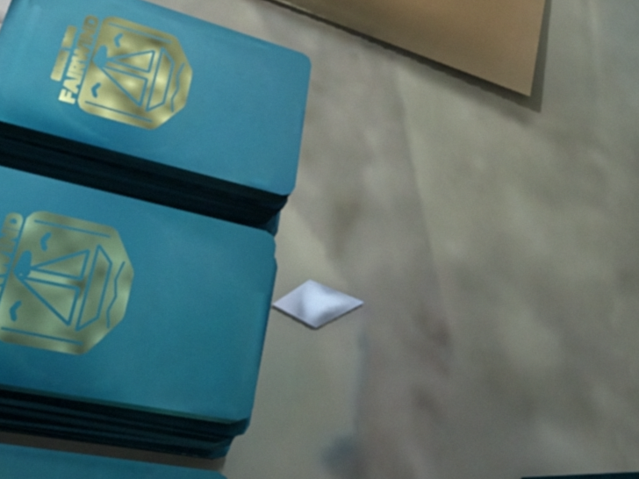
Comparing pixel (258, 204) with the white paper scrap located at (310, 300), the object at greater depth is the white paper scrap located at (310, 300).
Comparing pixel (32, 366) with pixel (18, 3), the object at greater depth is pixel (18, 3).
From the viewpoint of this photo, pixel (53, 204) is 17.7 cm away.
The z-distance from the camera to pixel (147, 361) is 17.4 cm.
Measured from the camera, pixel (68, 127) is 18.5 cm away.
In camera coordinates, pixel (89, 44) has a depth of 19.5 cm.
